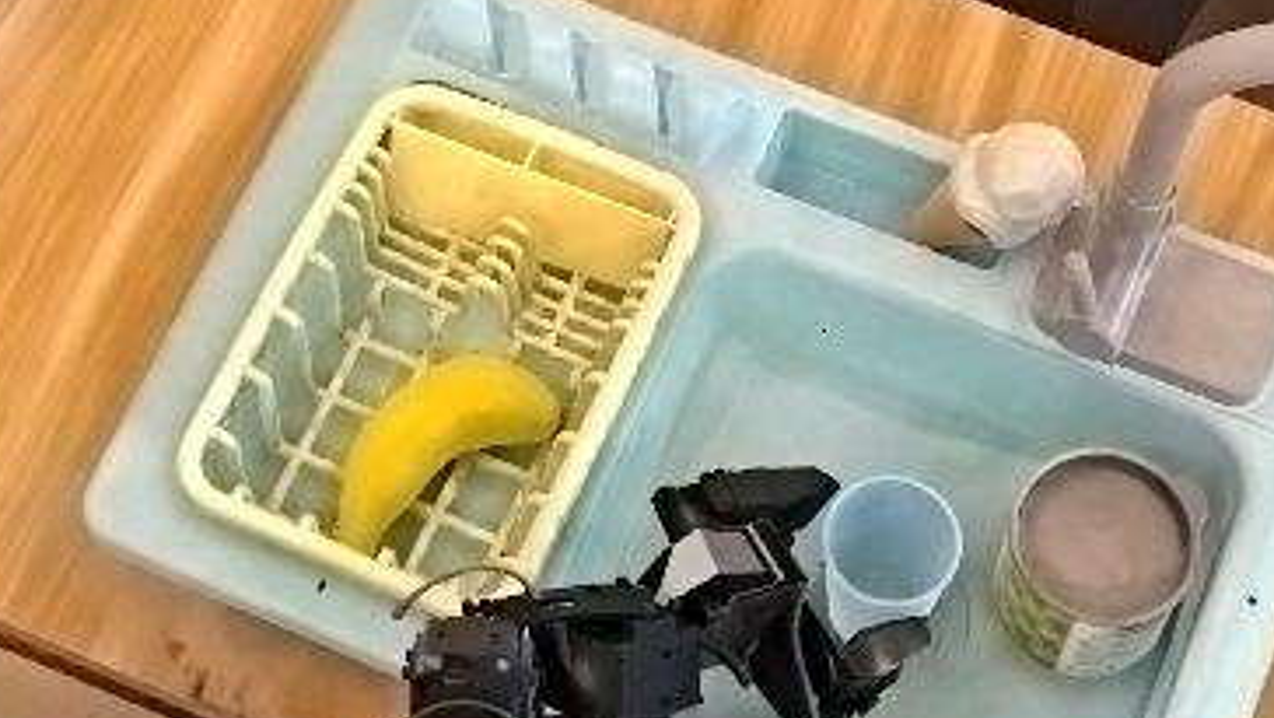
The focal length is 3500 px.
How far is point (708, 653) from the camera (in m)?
1.151
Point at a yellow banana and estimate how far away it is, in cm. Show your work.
Pixel: (502, 394)
Endpoints: (339, 503), (529, 375)
Size in the image = sqrt((529 - 339)**2 + (503 - 375)**2) = 229 px
Real size ~ 8.2 cm
Depth = focal length * real size / size in the image = 3500 * 8.2 / 229 = 125.3 cm
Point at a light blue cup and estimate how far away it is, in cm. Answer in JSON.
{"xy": [883, 579], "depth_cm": 125.9}
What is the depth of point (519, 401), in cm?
125.1
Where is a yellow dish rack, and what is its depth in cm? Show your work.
Pixel: (540, 211)
Endpoints: (277, 266), (608, 426)
Size in the image = sqrt((608 - 277)**2 + (426 - 266)**2) = 368 px
Real size ~ 13.2 cm
Depth = focal length * real size / size in the image = 3500 * 13.2 / 368 = 125.5 cm
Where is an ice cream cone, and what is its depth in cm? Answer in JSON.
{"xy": [1034, 187], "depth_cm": 122.7}
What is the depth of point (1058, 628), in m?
1.211
